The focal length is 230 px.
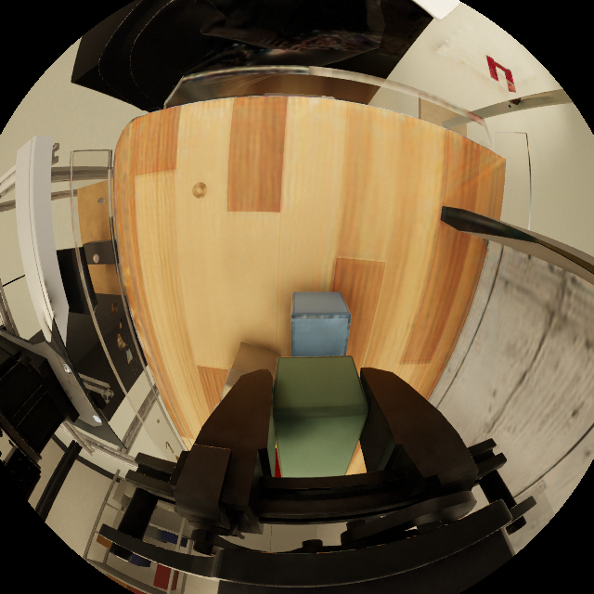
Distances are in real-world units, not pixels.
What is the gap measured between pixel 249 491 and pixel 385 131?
14.9 centimetres

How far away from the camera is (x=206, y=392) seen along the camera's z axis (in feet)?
0.554

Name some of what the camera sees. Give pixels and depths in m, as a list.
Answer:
- green arch block (325, 424): 0.064 m

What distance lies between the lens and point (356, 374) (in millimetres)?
77

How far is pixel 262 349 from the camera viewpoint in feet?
0.483

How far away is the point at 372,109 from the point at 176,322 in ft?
0.573

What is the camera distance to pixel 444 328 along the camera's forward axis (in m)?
0.144

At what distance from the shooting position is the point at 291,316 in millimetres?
107

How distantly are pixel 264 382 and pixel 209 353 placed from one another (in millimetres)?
98

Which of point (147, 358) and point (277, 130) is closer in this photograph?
point (277, 130)

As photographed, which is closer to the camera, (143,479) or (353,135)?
(143,479)

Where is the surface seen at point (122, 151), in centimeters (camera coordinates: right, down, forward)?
(-10.7, -8.9, 9.4)

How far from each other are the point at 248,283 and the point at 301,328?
43 mm

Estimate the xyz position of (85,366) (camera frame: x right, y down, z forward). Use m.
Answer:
(-0.388, 0.127, 0.290)

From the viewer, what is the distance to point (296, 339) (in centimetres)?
11.1

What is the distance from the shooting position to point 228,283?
0.131 m

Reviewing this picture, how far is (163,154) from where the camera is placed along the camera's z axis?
3.86 inches

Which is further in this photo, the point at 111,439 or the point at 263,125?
the point at 111,439
